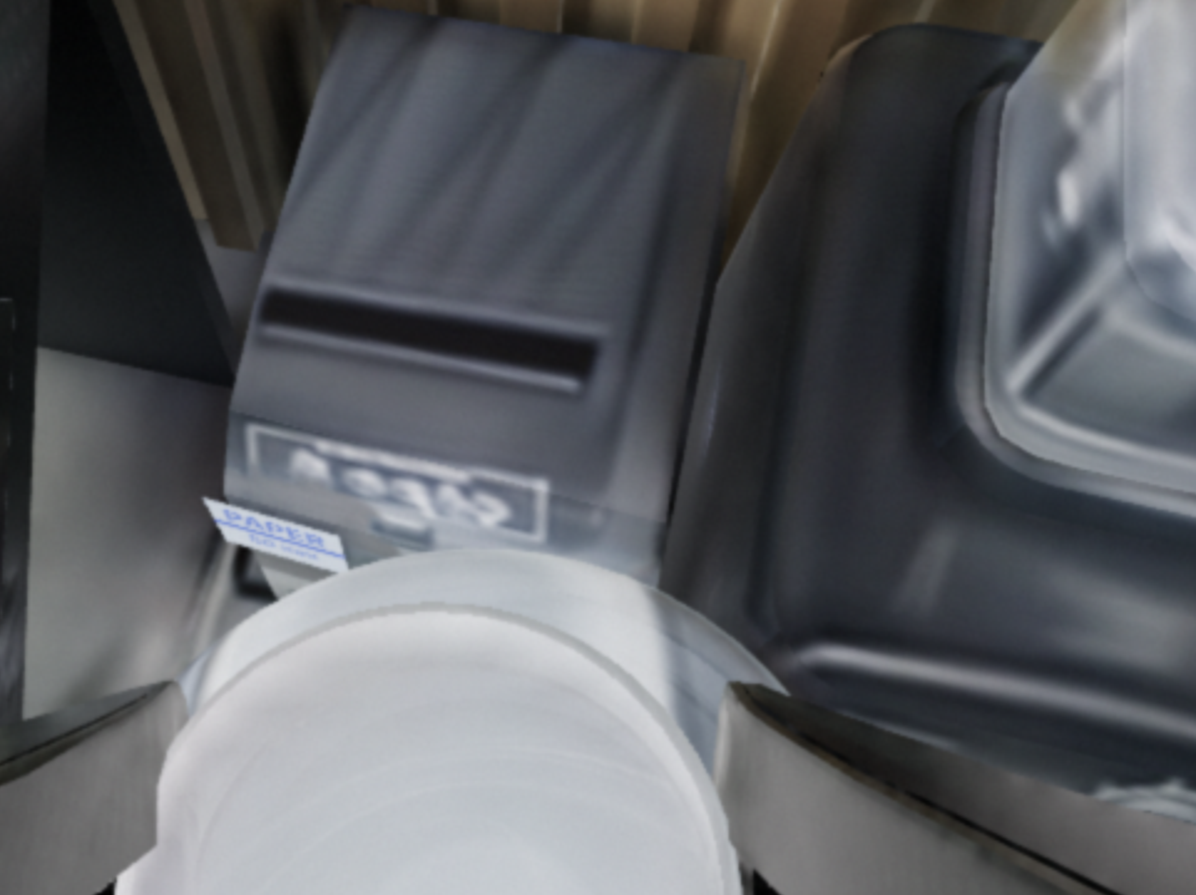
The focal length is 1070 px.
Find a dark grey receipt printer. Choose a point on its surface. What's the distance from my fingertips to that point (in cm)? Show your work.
Where the fingertips would meet: at (444, 766), depth ≈ 7.9 cm
Dark grey receipt printer: at (538, 289), depth ≈ 27.5 cm
Forward = object depth − fingertip depth = 27.5 − 7.9 = 19.6 cm
Right of the fingertips ≈ 2.0 cm
Down from the fingertips ≈ -8.2 cm
Distance = √(forward² + right² + down²) = √(19.6² + 2.0² + (-8.2)²) = 21.3 cm
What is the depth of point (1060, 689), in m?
0.194
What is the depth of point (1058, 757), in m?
0.191
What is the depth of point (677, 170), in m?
0.290
